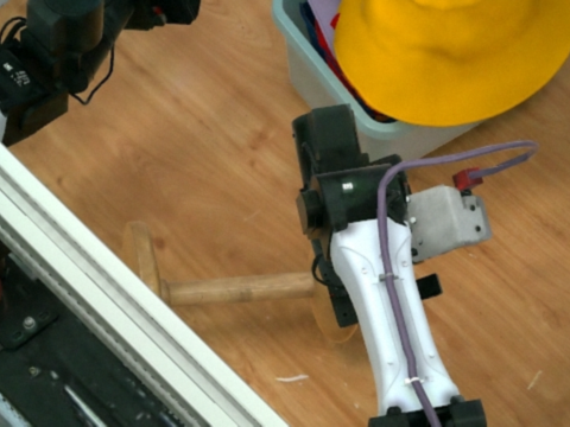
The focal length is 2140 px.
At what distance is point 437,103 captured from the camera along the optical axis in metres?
2.156

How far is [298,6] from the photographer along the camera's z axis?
2.285m

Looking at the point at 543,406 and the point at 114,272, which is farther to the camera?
the point at 543,406

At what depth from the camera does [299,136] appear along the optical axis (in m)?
1.874

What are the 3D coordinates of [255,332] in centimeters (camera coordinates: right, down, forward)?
(-3.0, 12.3, 221.4)

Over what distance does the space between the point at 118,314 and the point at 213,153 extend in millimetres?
1236

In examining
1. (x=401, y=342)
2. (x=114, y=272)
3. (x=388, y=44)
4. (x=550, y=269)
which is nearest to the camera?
(x=114, y=272)

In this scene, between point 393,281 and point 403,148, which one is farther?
point 403,148

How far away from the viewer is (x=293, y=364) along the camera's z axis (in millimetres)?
2197

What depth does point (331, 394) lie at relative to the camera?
2183 millimetres

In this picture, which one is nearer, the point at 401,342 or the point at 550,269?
the point at 401,342

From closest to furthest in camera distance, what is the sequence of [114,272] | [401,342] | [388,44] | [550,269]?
[114,272]
[401,342]
[388,44]
[550,269]

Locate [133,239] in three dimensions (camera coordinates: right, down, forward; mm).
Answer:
(-148, 25, 2096)

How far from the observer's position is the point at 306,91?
2324 mm

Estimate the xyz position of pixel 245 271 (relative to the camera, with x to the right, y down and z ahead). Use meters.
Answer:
(-0.042, 0.060, 2.250)

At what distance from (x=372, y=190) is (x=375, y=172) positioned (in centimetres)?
1.9

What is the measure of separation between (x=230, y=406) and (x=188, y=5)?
1.068 metres

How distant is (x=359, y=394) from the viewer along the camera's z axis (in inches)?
85.99

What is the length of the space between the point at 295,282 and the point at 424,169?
0.249 meters

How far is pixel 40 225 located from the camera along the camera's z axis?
1124 mm

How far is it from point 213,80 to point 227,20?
3.23 inches

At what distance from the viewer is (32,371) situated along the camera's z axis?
2175 millimetres

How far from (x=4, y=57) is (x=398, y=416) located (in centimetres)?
58.5
